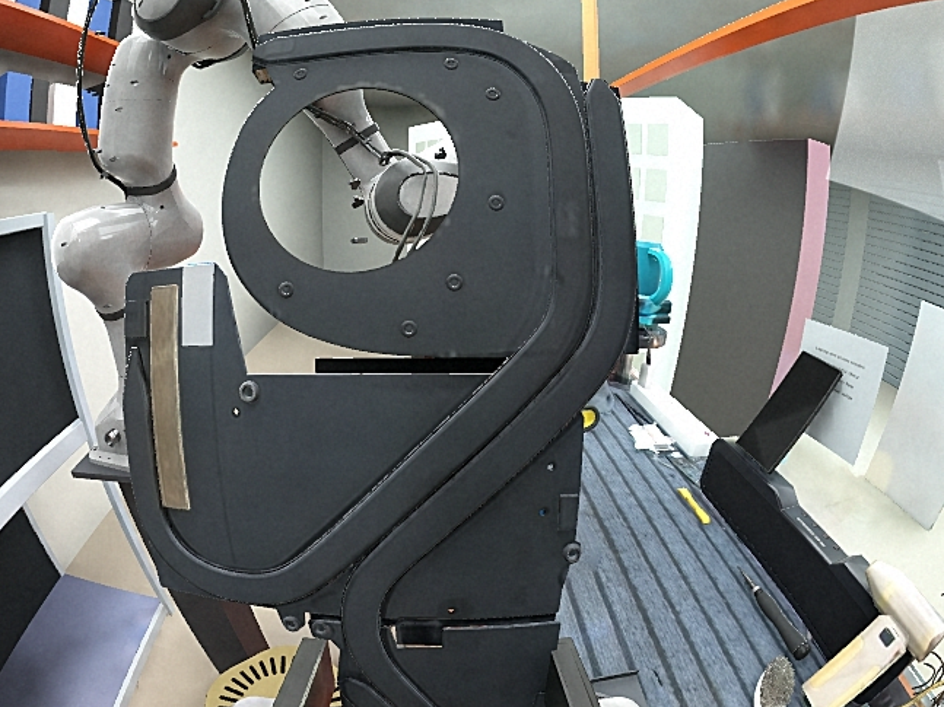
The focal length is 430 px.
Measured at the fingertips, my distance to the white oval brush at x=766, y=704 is 36 centimeters.
